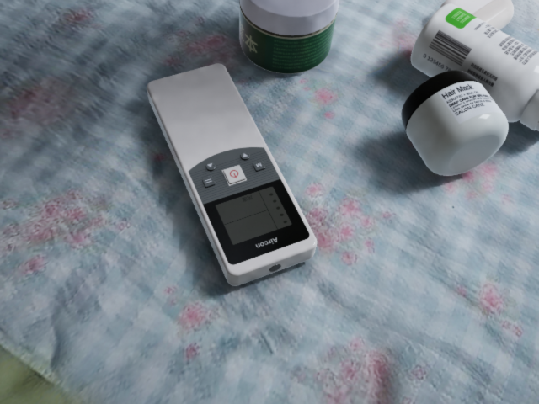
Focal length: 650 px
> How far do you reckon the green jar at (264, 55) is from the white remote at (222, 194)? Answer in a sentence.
It comes to 12.0 centimeters.
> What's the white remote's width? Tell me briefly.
Approximately 5.6 centimeters.
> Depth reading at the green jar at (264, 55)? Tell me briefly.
Somewhere near 44.8 centimeters.
